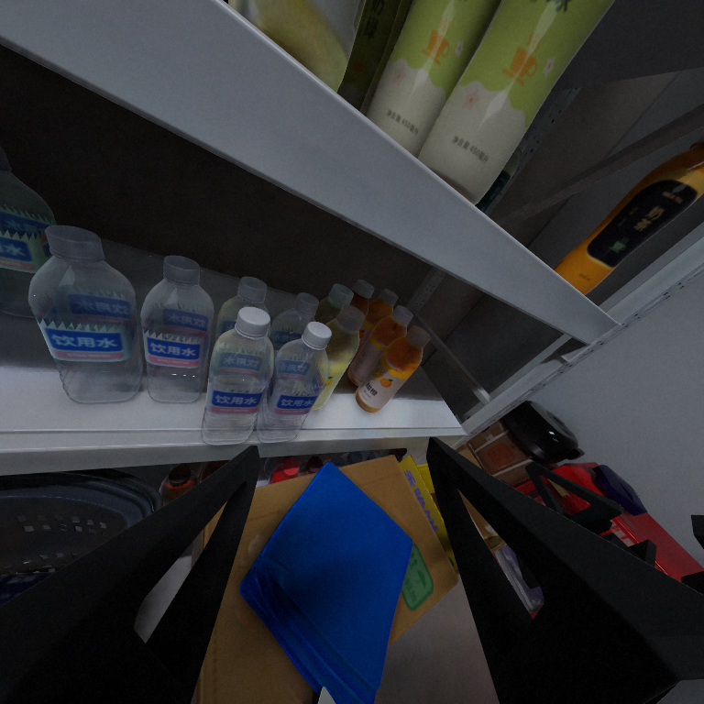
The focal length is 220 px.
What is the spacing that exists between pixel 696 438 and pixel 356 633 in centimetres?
163.3

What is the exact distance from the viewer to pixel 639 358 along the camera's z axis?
110.5cm

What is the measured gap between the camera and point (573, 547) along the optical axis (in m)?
0.047

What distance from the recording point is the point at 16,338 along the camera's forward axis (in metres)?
0.282

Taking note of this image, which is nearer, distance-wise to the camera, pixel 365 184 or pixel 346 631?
pixel 365 184

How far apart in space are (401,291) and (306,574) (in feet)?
2.660

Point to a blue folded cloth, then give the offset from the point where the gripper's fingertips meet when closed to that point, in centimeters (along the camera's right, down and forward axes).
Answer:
(322, 577), offset (-3.0, 20.9, 14.3)

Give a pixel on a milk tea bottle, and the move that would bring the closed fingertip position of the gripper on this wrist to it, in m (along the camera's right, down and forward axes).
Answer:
[602,255], offset (0.387, -0.197, 0.228)

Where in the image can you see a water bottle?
(235,391)

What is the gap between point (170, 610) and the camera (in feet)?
0.227

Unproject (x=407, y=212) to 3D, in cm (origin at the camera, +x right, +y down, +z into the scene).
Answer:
(4.1, -10.3, 16.2)

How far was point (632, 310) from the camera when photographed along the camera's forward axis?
36.5 cm

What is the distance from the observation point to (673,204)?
0.957ft

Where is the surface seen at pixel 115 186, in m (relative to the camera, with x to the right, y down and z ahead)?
(-0.509, -0.356, 0.472)

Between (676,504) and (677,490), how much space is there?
0.196 feet

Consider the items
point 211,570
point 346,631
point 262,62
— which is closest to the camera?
point 211,570

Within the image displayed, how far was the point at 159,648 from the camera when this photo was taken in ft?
0.210

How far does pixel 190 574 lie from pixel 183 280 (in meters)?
0.234

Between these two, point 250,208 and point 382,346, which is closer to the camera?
point 382,346

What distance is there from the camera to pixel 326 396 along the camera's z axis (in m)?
0.384
